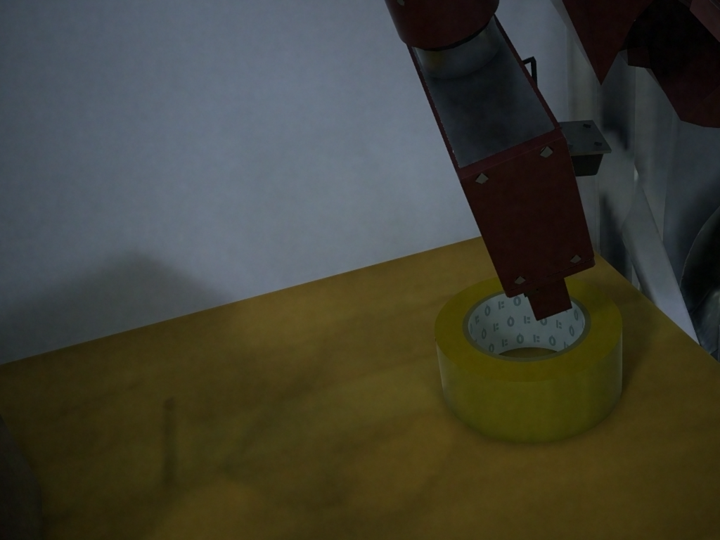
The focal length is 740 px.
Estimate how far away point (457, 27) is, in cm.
30.8
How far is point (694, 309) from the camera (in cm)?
64.6
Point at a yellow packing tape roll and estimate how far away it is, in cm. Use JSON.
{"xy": [589, 392], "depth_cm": 45.7}
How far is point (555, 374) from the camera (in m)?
0.447
